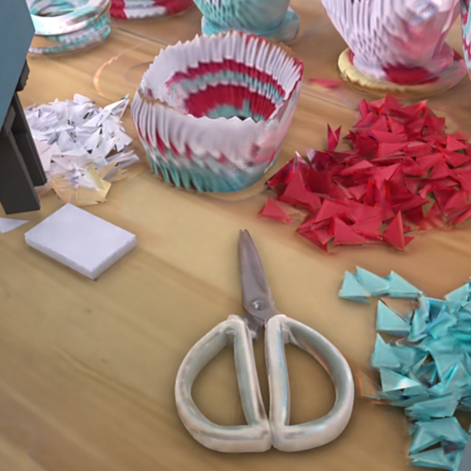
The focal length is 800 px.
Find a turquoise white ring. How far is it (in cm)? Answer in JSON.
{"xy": [92, 43], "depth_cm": 73.2}
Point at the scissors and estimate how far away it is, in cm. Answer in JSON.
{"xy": [255, 289], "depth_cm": 47.2}
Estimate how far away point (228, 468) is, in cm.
39.4
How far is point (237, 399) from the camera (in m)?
0.425
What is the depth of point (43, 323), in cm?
48.0
